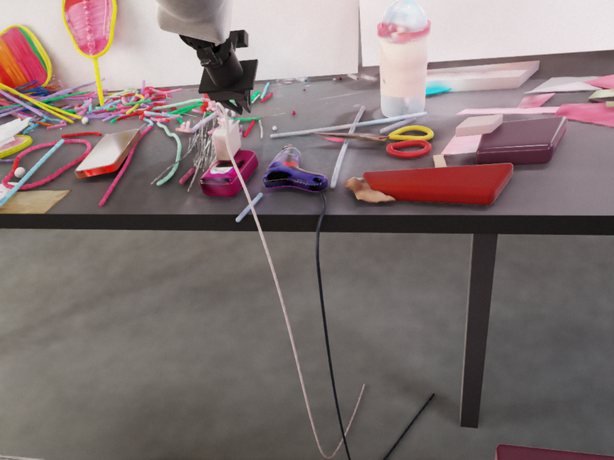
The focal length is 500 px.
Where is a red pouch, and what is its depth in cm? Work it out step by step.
Pixel: (418, 187)
Opposite edges: (379, 191), (506, 183)
Size in pixels = √((506 - 379)² + (191 - 183)²) = 127 px
Real size ≈ 17.8 cm
Distance = focal length × real size / size in pixels = 500 × 17.8 / 127 = 70.1 cm
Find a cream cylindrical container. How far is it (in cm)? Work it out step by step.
Pixel: (411, 73)
Opposite edges: (379, 70), (426, 67)
Size in pixels = √((426 - 379)² + (70 - 67)²) = 47 px
Real size ≈ 8.4 cm
Distance = focal length × real size / size in pixels = 500 × 8.4 / 47 = 89.4 cm
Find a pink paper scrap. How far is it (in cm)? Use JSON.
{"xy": [488, 110], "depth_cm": 93.0}
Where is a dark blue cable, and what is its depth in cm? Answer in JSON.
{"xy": [316, 242], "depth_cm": 70.9}
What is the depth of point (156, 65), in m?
1.261
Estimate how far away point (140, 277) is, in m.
1.854
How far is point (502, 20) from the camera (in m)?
0.998
